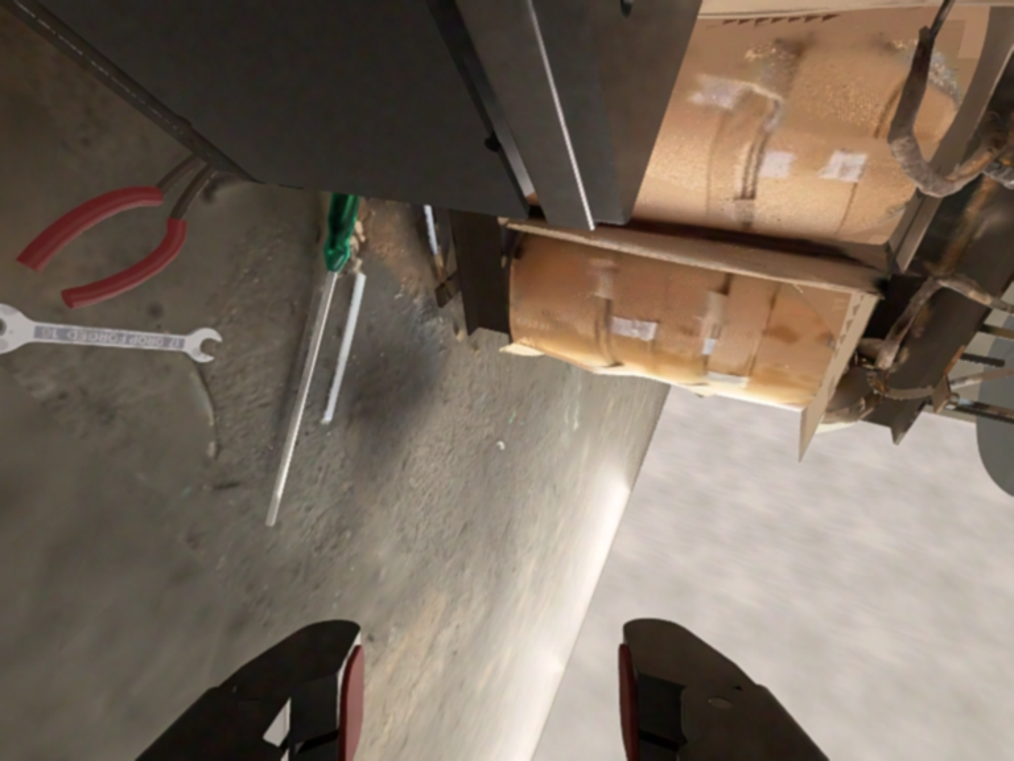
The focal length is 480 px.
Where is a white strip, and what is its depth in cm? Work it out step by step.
Pixel: (357, 291)
Opposite edges: (327, 420), (362, 275)
Size in the image = sqrt((362 - 327)^2 + (420 - 275)^2) = 149 px
Actual size ≈ 20.0 cm
Depth = focal length * actual size / size in the image = 480 * 20.0 / 149 = 64.4 cm
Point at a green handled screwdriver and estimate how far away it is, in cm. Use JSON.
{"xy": [336, 239], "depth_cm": 56.1}
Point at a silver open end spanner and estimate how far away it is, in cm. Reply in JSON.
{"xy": [13, 336], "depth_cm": 34.2}
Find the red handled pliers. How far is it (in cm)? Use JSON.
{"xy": [44, 253], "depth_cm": 33.8}
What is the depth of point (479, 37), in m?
0.097
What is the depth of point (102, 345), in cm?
39.2
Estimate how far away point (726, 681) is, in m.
0.151
